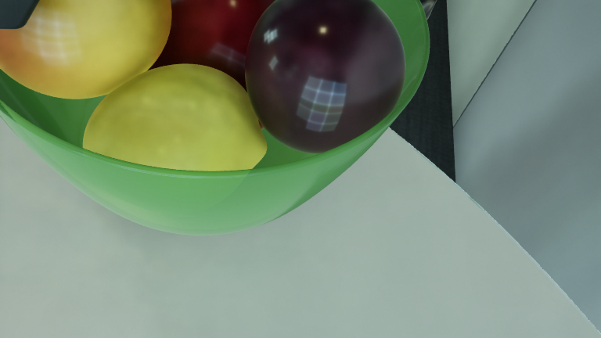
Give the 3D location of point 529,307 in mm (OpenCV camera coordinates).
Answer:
(99, 60, 209)

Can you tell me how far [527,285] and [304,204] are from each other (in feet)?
0.35

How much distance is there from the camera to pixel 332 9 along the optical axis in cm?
13.9

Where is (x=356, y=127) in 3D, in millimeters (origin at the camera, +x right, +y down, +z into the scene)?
(17, -13, 147)

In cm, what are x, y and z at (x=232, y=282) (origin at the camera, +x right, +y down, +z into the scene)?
(-2.7, 4.5, 19.2)

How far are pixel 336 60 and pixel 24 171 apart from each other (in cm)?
14.8

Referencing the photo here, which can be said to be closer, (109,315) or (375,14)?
(375,14)

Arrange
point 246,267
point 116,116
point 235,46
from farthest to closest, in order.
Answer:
point 246,267
point 235,46
point 116,116

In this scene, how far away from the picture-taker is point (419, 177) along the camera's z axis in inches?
9.52

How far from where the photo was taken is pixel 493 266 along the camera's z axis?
8.60 inches

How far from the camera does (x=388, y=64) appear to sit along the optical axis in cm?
14.3

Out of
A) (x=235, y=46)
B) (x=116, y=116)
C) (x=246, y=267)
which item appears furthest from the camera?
(x=246, y=267)

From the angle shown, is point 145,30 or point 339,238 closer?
point 145,30

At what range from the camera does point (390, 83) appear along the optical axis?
0.477 feet

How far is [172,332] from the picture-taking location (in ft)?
0.58

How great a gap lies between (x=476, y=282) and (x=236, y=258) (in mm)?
105

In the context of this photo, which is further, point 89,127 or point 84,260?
point 84,260

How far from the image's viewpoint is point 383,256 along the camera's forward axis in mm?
211

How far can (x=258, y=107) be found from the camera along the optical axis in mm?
151

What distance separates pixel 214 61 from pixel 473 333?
5.87 inches

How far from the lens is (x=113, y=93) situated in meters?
0.15

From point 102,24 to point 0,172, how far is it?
0.356ft

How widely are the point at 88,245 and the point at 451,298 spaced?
151 mm
